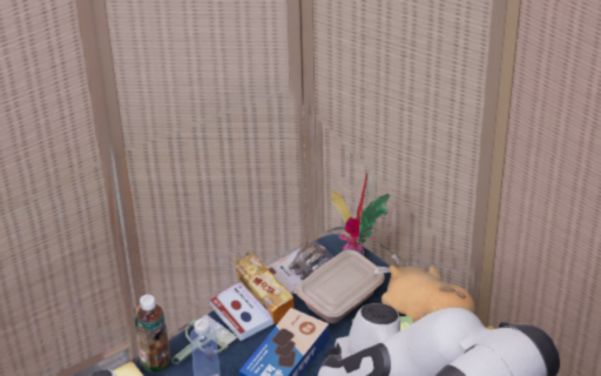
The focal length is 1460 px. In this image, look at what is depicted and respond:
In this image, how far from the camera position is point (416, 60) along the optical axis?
3.241m

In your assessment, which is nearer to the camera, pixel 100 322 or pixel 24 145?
pixel 24 145

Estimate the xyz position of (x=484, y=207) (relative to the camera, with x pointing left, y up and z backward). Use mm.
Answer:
(-430, -45, -3428)

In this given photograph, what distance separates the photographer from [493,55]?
10.236 feet

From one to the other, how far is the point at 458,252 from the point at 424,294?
1.298ft

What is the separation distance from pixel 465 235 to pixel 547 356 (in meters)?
1.264

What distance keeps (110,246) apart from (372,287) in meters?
0.881

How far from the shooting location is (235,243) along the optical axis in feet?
12.627

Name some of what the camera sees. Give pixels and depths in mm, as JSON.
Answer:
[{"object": "colourful feather shuttlecock", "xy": [371, 209], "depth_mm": 3373}, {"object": "clear water bottle", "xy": [202, 344], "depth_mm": 3035}, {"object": "blue cookie box", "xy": [299, 335], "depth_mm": 3165}, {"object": "yellow snack package", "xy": [268, 290], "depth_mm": 3260}, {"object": "brown tea bottle", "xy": [154, 347], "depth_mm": 3097}]

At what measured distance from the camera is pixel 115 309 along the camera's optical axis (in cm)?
399.6

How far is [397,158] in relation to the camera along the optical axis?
346.8cm

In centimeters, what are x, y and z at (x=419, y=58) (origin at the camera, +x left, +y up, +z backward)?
(-26.3, 28.6, -323.1)

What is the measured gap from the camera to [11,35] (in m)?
3.263

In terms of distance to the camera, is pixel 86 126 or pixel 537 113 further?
pixel 86 126

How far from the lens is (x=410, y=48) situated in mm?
3227

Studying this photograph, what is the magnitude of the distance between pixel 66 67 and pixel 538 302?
124.6 cm

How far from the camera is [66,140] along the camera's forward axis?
3.535 meters

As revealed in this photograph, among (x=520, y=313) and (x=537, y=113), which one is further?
(x=520, y=313)
